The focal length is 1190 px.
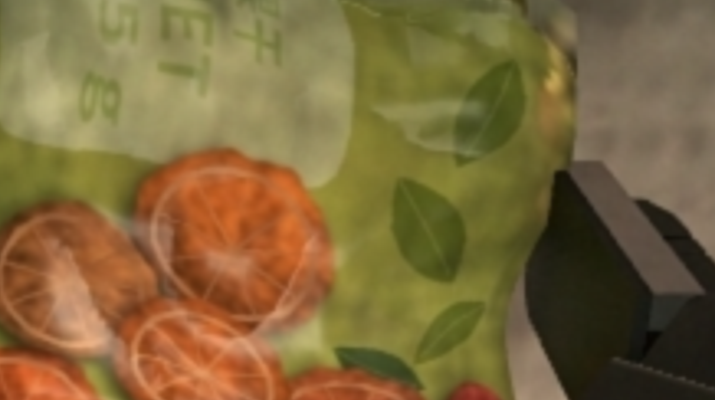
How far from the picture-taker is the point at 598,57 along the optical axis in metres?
0.20

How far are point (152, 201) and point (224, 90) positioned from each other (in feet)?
0.05

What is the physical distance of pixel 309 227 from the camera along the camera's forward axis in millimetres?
137

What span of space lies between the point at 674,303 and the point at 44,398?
0.07m

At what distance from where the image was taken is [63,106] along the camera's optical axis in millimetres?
130

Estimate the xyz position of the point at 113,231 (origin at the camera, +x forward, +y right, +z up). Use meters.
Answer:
(0.133, -0.028, -0.004)

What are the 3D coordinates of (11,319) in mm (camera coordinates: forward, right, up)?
(138, -41, -14)

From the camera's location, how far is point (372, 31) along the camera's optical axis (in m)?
0.14

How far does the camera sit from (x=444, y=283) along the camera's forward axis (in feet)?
0.48

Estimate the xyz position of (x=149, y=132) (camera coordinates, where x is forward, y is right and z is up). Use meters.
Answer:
(0.131, -0.023, 0.007)

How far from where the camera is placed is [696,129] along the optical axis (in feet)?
0.68

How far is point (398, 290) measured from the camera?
143 mm

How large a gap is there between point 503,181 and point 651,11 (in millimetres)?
68

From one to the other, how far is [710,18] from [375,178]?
0.09 metres

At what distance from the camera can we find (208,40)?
132mm

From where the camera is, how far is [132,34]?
129mm

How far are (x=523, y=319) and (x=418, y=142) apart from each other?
3.39 inches
